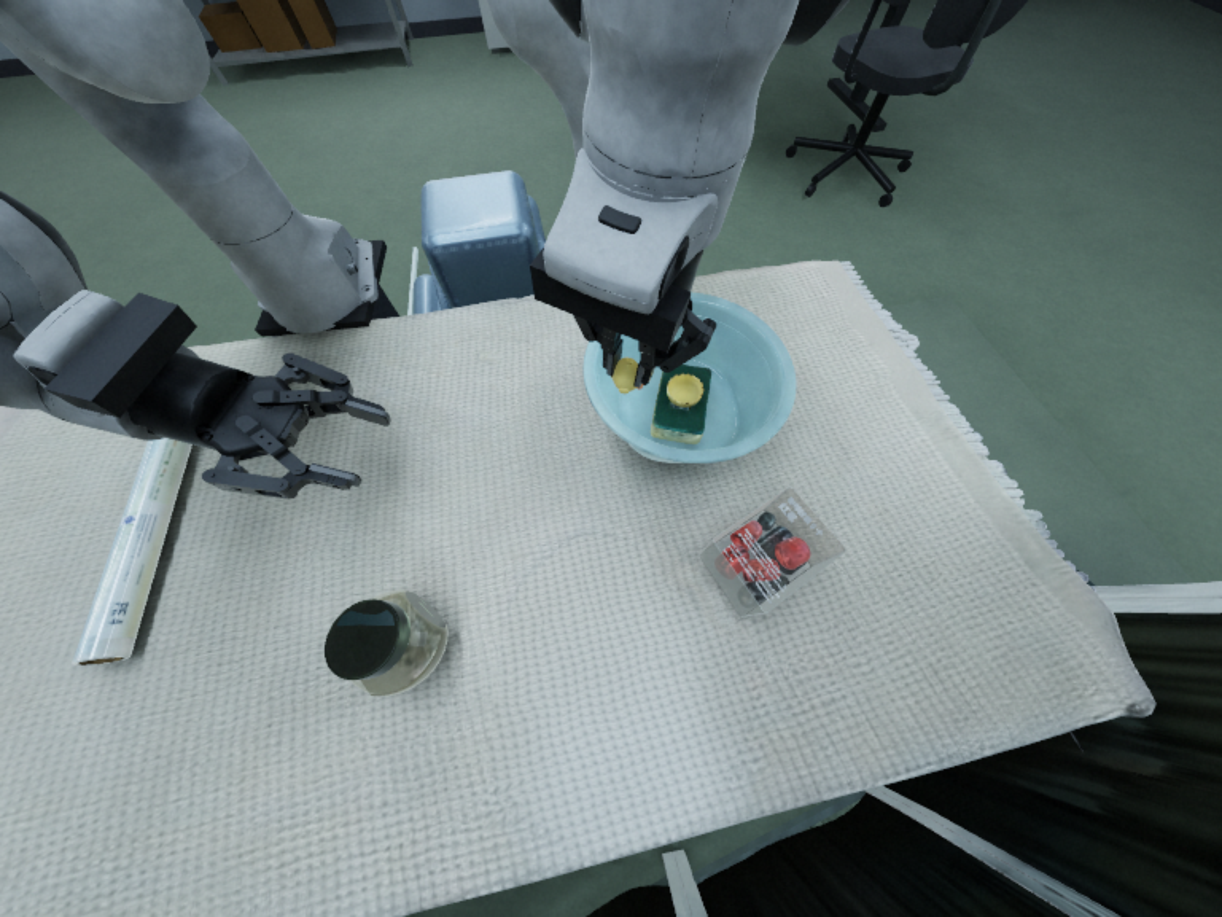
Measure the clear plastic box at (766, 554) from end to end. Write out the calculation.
Real size ≈ 12.8 cm
Opposite edges: (722, 589), (817, 515)
Apparent size = √((817 - 722)² + (589 - 515)²) = 120 px
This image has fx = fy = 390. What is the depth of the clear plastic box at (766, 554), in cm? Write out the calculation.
Depth = focal length · real size / apparent size = 390 · 12.8 / 120 = 41.6 cm
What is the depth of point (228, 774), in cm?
37.5
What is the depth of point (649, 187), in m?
0.189
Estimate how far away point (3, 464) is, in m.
0.524
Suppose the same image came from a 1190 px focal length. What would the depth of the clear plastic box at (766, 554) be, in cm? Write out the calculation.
Depth = focal length · real size / apparent size = 1190 · 12.8 / 120 = 126.9 cm
